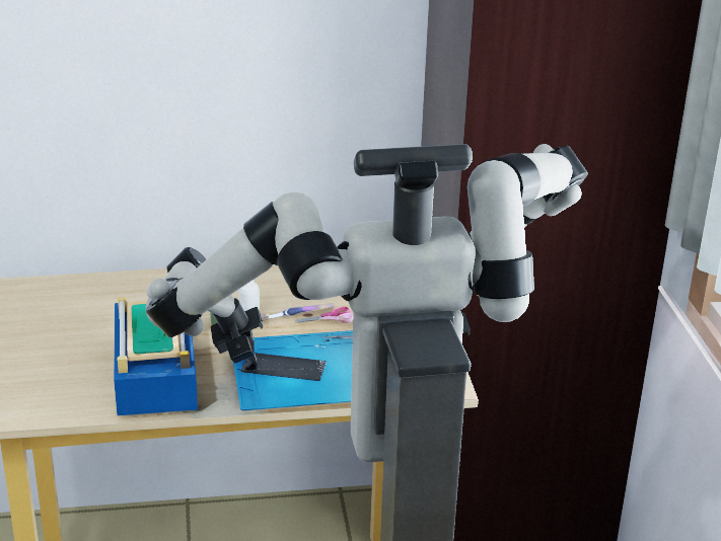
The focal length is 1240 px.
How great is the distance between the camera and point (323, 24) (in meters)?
2.797

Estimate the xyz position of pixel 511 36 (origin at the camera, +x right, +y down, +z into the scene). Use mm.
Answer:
(296, -458, 2432)

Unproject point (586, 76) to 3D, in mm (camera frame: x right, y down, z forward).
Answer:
(455, -391, 2498)

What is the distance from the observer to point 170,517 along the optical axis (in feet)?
10.978

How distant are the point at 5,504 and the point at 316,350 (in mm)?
1261

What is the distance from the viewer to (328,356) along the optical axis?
2.524m

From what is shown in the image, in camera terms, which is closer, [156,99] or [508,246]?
[508,246]

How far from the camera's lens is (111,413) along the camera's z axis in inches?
92.07

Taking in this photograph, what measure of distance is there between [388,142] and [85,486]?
126.1 cm

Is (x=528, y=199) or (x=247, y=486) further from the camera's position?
(x=247, y=486)

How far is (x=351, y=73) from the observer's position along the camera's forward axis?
2.864m

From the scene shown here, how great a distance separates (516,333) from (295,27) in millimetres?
850

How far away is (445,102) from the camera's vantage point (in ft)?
8.800

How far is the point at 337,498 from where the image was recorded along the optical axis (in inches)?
135.00

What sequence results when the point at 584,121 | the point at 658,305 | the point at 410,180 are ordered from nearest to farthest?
the point at 410,180
the point at 584,121
the point at 658,305

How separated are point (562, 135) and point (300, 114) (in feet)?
2.156

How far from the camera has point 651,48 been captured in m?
2.488
